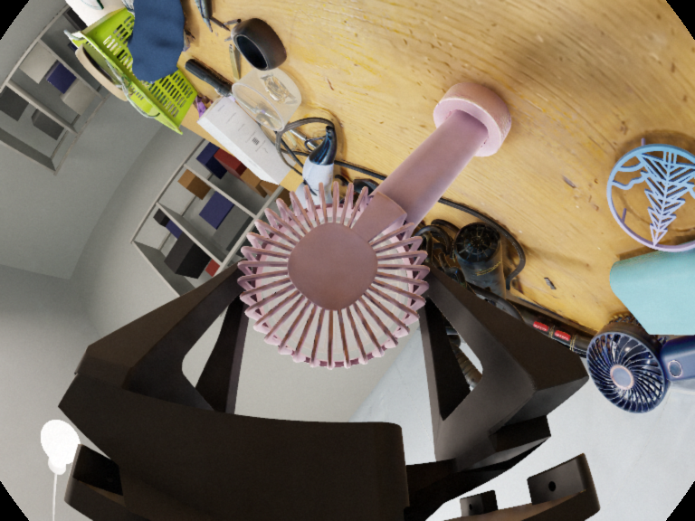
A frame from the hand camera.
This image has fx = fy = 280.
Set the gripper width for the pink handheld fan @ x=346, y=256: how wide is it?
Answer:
About 66 millimeters.
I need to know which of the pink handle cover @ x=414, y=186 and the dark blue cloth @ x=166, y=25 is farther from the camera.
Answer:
The dark blue cloth.
